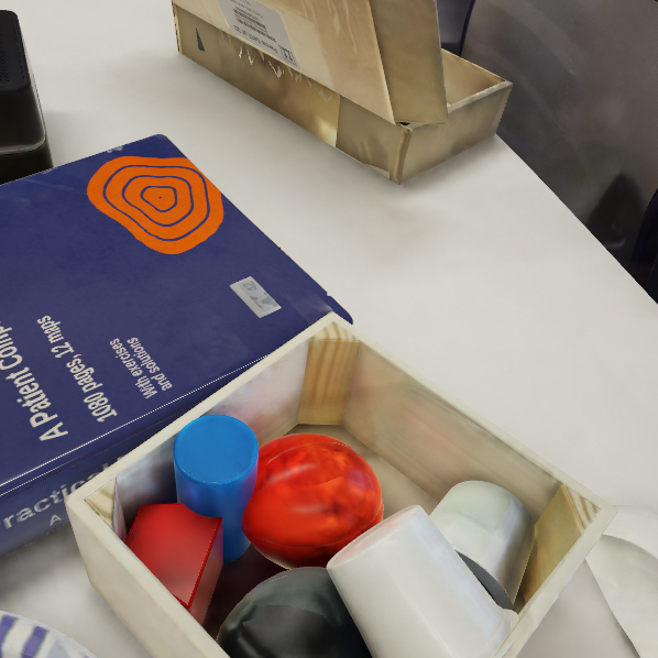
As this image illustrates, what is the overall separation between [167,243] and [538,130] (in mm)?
641

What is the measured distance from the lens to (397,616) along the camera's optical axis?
196mm

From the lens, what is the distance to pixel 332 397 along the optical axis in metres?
0.303

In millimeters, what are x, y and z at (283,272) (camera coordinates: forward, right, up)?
(329, -23, 28)

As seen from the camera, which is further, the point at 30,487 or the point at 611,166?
the point at 611,166

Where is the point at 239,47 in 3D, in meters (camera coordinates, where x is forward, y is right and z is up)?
(0.522, -0.070, 0.218)

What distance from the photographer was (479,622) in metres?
0.198

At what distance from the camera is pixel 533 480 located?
0.813 ft

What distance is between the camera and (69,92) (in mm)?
520

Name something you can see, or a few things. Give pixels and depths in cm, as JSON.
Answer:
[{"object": "cardboard box", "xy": [325, 11], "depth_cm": 39.4}, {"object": "blue cylinder", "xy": [221, 448], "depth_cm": 23.0}, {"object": "white cup-shaped container", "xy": [434, 602], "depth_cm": 19.7}]

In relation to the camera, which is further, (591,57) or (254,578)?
(591,57)

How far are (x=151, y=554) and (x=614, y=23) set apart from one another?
72.8 centimetres

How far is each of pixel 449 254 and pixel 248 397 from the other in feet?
0.692

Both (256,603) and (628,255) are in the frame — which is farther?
(628,255)

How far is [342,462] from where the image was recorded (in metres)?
0.249

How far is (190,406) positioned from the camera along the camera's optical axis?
27.1 centimetres

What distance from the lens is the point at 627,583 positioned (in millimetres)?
281

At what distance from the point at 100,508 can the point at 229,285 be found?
0.136 metres
